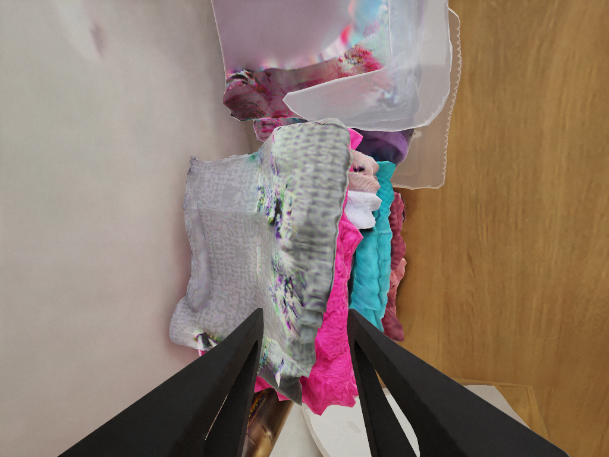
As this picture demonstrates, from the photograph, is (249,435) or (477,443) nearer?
(477,443)

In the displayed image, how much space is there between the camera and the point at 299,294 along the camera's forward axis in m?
0.103

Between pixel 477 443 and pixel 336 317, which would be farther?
pixel 336 317

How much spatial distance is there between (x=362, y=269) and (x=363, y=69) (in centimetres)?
15.1

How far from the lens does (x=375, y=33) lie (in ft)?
0.460

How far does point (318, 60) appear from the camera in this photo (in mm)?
168

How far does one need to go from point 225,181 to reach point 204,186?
0.87 inches

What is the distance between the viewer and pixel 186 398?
4.6cm

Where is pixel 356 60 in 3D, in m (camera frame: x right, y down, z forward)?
(0.039, -0.126, 0.152)

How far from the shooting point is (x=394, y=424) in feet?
0.245

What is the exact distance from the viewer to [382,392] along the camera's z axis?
8.2 centimetres

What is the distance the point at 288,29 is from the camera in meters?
0.172

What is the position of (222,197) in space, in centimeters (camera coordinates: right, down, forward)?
(-6.3, -2.4, 15.4)

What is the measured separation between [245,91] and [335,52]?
0.090m

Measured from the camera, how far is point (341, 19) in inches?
6.07

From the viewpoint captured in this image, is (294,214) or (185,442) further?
(294,214)

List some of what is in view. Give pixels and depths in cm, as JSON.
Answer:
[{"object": "folded grey garment", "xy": [291, 203], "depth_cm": 10.7}]

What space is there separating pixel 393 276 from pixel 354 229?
0.452ft
